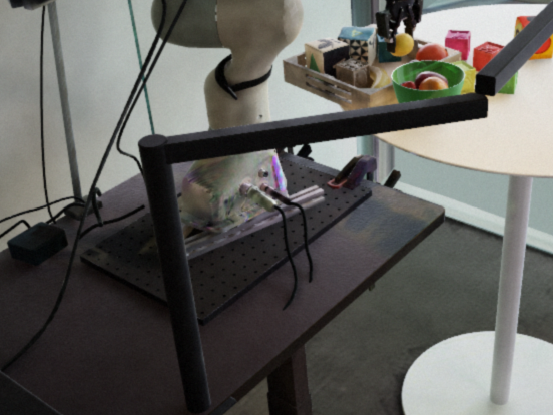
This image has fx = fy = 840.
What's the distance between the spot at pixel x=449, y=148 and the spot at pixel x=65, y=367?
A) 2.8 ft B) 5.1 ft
A) 2.8 ft

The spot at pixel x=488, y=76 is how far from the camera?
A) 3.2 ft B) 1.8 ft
A) 3.2 ft

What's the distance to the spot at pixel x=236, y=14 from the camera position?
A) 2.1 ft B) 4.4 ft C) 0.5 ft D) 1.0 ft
B) 4.4 ft

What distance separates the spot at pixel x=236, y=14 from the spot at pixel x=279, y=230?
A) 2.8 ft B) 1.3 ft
B) 1.3 ft

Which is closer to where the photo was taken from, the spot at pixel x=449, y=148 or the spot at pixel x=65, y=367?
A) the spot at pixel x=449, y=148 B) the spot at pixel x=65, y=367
B) the spot at pixel x=65, y=367

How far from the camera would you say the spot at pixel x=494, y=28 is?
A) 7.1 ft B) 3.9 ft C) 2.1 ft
A) 7.1 ft

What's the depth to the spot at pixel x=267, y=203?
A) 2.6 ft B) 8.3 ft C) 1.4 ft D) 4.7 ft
D) 4.7 ft

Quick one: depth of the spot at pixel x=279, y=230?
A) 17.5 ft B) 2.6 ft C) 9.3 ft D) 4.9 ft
D) 4.9 ft

